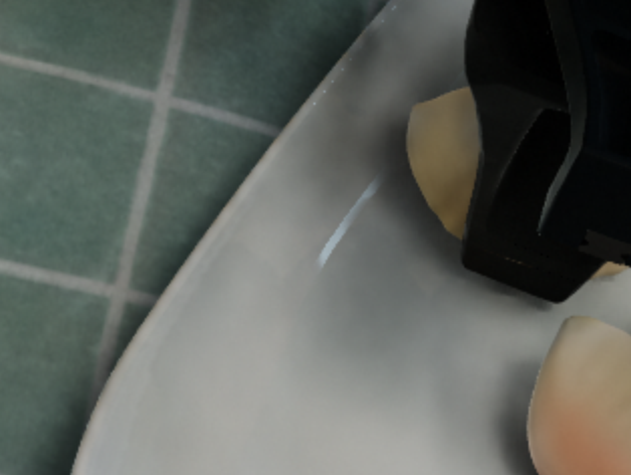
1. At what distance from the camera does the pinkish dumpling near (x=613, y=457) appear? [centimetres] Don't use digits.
thirty-two centimetres
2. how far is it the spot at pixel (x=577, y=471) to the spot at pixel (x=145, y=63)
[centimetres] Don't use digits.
twelve centimetres
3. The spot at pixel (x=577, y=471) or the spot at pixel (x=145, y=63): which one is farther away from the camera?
the spot at pixel (x=145, y=63)
